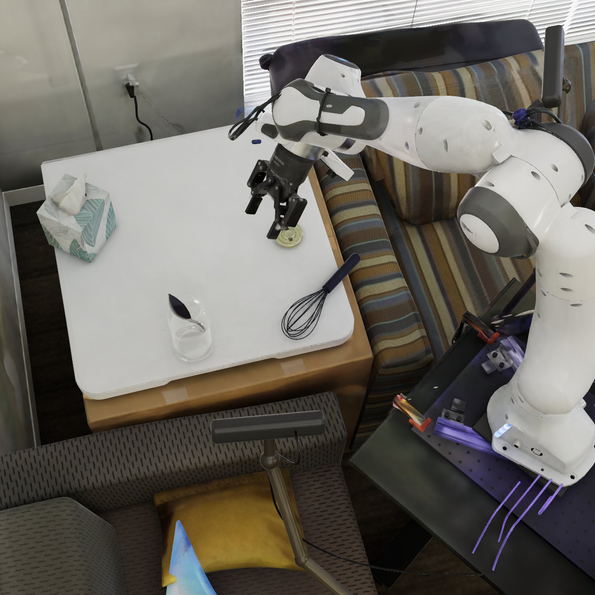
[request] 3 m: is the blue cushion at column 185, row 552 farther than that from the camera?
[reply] no
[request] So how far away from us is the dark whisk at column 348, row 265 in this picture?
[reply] 2.05 m
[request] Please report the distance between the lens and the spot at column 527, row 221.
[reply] 1.25 m
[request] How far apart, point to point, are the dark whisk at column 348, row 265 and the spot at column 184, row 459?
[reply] 0.55 m
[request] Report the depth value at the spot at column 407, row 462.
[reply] 1.80 m
